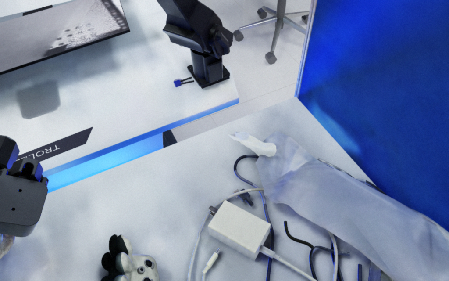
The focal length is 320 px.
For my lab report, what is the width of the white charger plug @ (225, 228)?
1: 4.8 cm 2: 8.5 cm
1: 4.8 cm
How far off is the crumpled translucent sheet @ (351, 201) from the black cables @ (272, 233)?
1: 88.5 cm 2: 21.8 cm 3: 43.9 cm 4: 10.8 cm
4: 10.8 cm
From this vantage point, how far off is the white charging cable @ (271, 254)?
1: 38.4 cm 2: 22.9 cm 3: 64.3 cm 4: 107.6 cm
1: 38.4 cm
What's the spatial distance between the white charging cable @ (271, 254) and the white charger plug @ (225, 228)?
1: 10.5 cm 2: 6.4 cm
2: 6.4 cm
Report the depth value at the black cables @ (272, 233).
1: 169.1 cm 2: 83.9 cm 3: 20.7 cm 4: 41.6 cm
4: 41.6 cm
